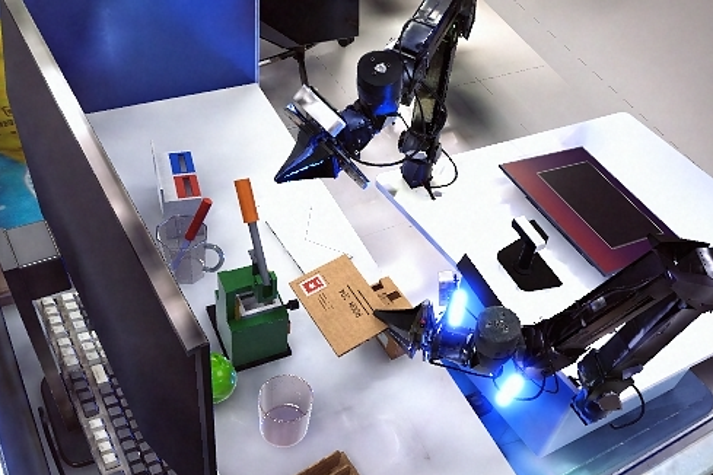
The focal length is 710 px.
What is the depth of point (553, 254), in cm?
144.2
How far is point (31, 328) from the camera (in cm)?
81.5
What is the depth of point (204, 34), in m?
1.44
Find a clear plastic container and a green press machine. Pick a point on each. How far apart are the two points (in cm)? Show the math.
Clear plastic container: pixel (283, 417), depth ≈ 108.2 cm
Green press machine: pixel (258, 334), depth ≈ 108.4 cm
Difference across the image ≈ 13.3 cm
Depth difference = 108.4 − 108.2 = 0.2 cm
Total distance = √(difference across the image² + depth difference²) = √(13.3² + 0.2²) = 13.3 cm
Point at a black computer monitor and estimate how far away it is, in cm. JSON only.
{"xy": [89, 239], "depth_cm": 69.6}
